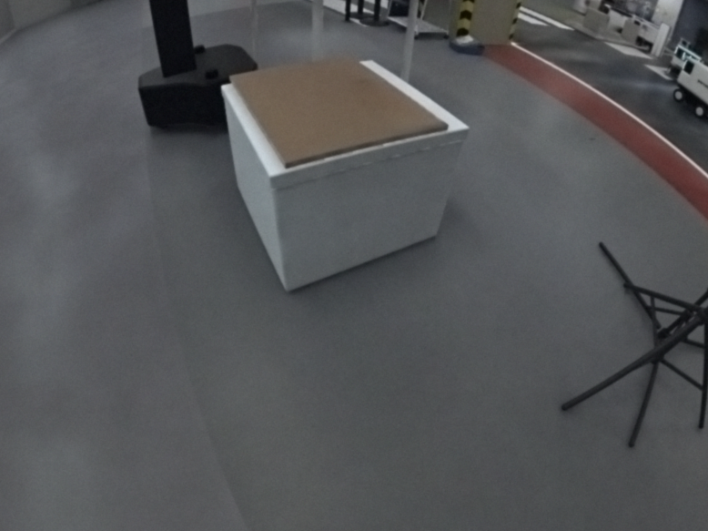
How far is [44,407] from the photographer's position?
797mm

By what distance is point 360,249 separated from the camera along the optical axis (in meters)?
1.173

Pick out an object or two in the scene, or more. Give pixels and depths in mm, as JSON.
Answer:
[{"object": "brown board", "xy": [307, 121], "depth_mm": 919}, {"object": "white box", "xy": [407, 182], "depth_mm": 1045}]

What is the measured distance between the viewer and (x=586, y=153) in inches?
75.13

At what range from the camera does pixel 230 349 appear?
1.013 meters

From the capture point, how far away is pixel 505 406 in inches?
37.28

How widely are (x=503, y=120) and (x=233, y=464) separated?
2.210 metres

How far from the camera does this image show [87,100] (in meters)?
2.036

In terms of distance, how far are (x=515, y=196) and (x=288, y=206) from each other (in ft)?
3.682

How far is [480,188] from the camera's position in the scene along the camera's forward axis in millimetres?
1565

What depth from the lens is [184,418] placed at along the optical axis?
0.866 metres

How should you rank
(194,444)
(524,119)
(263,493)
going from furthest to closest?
(524,119) → (194,444) → (263,493)

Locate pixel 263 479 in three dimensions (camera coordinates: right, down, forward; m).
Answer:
(-0.219, 0.526, 0.792)

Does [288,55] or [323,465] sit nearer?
[323,465]

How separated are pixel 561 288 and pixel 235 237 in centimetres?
121.1

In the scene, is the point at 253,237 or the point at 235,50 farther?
the point at 235,50

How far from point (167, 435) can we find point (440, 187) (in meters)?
1.084

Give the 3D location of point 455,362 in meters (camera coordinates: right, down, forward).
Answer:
(0.294, 0.285, 1.033)
